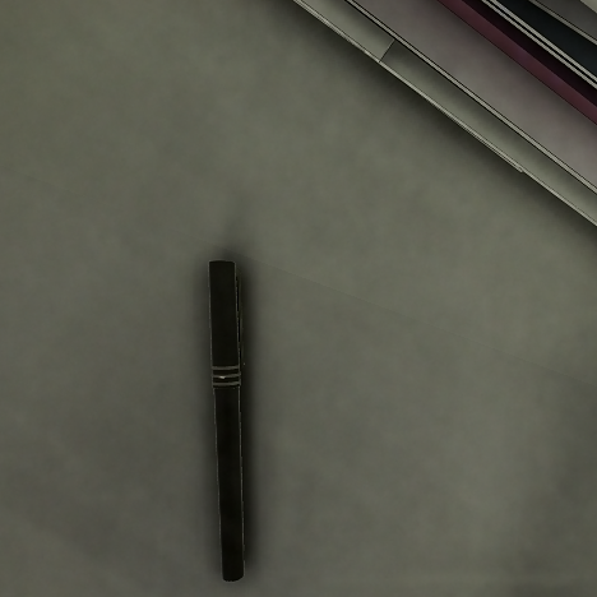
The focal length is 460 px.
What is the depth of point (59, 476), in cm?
19.9
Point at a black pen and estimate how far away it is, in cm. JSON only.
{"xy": [223, 397], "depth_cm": 18.7}
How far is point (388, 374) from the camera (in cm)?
19.9
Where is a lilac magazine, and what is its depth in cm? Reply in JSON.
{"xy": [482, 69], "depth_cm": 16.8}
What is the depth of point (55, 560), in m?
0.202
